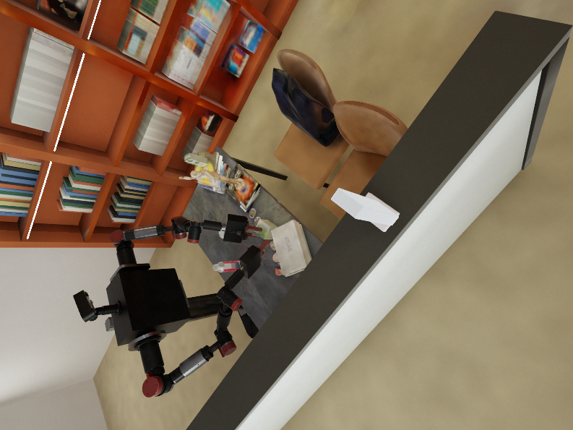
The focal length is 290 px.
Between the dark blue backpack at (300, 105) and the wooden figure mannequin at (241, 183), the greater distance from the camera belongs to the wooden figure mannequin.
The depth of point (43, 157) is 1.99 m.
A straight line from the dark blue backpack at (300, 105) to the wooden figure mannequin at (241, 183) would be 0.52 m long.
